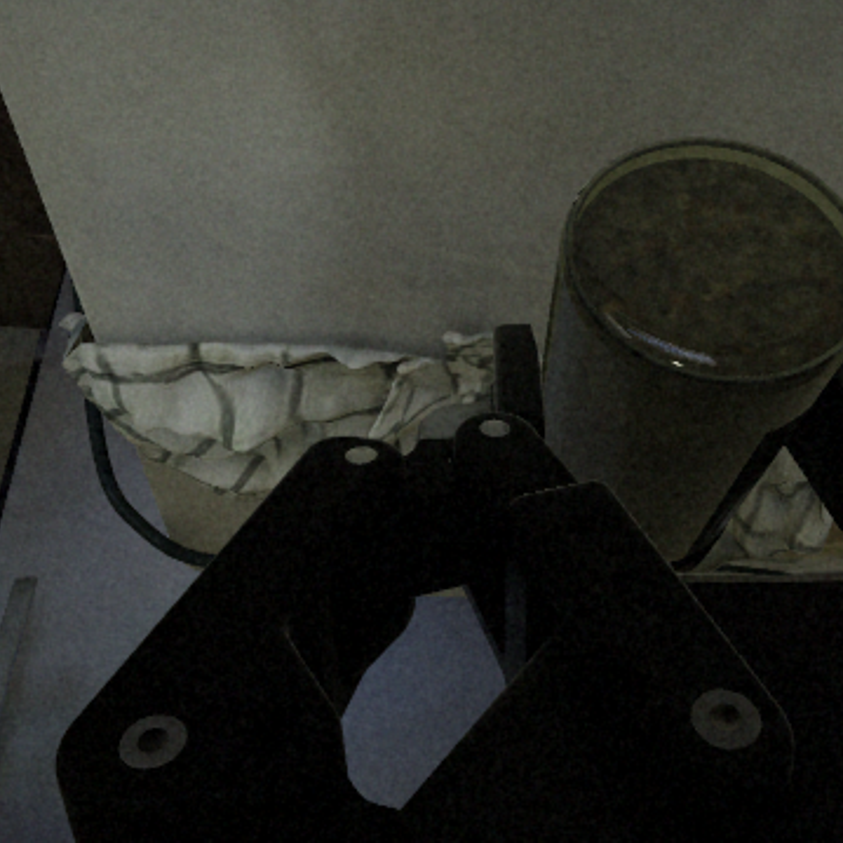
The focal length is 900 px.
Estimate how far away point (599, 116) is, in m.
0.23
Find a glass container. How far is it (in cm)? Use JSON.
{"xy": [672, 257], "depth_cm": 12.1}
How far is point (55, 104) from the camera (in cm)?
22.8
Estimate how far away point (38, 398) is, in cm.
128.1
